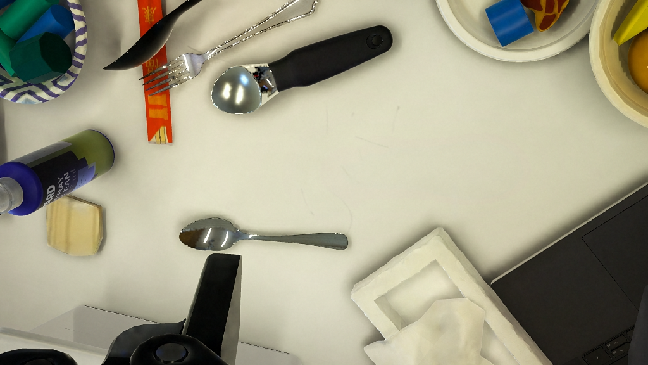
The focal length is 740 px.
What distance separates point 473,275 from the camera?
70.5 cm

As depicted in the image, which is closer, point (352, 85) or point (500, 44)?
point (500, 44)

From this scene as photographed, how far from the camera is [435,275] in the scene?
2.381ft

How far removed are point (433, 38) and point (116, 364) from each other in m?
0.591

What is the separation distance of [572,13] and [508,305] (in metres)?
0.276

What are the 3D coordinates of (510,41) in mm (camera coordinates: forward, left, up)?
(639, -162, 122)

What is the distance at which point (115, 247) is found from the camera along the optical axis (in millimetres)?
815

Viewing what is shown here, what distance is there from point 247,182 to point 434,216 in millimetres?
192

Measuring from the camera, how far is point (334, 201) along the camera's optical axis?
2.425ft

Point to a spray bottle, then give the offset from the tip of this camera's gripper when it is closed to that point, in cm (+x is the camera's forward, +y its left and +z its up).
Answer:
[57, 180], offset (50.7, 27.1, 2.4)

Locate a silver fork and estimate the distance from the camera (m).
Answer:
(293, 7), 0.687 m

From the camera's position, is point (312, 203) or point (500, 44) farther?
point (312, 203)

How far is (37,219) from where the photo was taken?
32.60 inches

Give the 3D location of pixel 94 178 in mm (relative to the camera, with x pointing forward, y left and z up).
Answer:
(756, 236, 4)

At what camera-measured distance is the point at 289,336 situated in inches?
31.40

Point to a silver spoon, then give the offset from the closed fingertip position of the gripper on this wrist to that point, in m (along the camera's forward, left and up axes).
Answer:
[200,238], offset (0.603, 0.154, -0.037)

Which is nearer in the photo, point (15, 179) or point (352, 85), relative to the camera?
point (15, 179)

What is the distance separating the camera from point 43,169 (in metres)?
0.667

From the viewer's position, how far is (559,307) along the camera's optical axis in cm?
69.7

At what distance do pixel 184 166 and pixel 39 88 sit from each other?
164 millimetres

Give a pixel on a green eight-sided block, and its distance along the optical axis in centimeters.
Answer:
[52,59], 69.6 centimeters
